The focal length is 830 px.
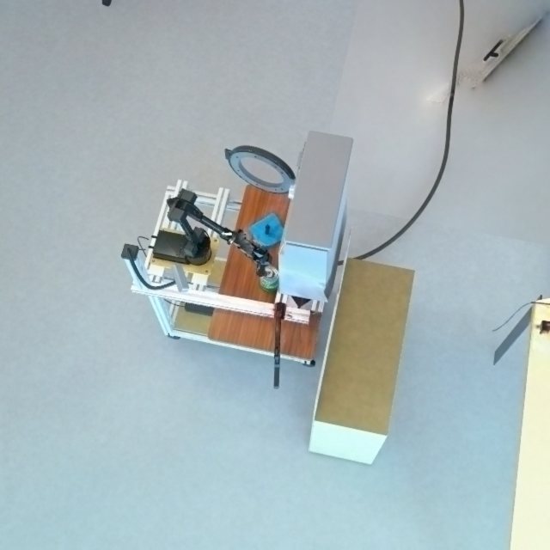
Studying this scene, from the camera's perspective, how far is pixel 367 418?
9.420 feet

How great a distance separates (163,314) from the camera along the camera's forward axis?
328.1 centimetres

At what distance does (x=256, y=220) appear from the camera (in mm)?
2996

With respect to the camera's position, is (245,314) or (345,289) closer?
(245,314)

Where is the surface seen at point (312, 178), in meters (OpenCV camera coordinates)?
(0.113, -0.291, 2.508)

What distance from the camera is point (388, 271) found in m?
3.076

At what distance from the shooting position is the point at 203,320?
11.460 feet

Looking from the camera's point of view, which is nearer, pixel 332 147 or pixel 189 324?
pixel 332 147

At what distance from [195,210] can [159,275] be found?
1.352ft

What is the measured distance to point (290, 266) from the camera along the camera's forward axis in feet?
8.509

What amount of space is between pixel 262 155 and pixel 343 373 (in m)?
0.816

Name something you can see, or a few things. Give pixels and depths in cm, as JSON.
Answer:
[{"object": "grey washing machine door", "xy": [253, 168], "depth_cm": 282.4}, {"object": "large rectangular box", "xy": [369, 351], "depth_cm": 296.2}]

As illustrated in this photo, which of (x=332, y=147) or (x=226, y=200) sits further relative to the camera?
(x=226, y=200)

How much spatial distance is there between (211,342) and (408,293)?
0.904 m

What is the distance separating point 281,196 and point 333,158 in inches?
20.72

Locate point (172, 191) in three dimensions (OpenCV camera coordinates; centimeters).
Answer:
(-38.0, -31.0, 308.0)

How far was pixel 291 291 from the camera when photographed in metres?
2.802

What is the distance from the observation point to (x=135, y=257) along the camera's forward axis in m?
2.583
